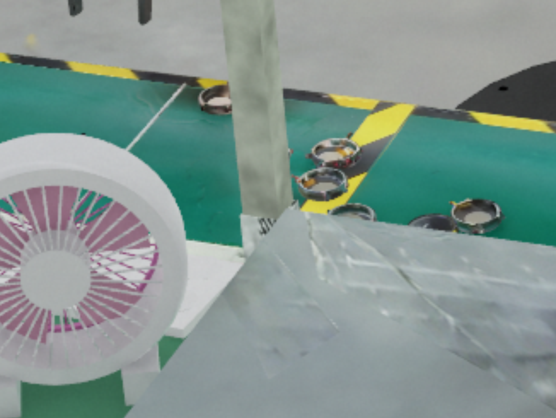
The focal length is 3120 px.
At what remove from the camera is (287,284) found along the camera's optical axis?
2727 millimetres

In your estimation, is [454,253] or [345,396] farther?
[454,253]

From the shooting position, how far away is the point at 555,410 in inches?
99.50

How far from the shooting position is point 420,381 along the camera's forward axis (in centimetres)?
257.9

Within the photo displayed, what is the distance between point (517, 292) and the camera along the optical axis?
2684 mm

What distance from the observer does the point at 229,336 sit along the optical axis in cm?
266.1

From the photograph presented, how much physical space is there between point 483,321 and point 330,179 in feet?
1.313

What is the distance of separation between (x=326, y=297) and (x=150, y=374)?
0.545ft

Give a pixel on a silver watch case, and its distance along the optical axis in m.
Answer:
[468,212], 2.935 m

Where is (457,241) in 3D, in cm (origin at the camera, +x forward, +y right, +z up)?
(276.4, 15.9, -2.9)

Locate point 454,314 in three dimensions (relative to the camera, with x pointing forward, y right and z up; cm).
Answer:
(266.2, 15.0, -9.0)

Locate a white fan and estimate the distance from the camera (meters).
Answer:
(84, 348), 2.732 meters

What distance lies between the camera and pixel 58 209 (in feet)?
8.626

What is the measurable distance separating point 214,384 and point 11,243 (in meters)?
0.213

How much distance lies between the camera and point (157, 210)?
103.85 inches

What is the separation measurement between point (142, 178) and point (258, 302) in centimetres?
15.8

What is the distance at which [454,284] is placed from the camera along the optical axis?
270.4cm
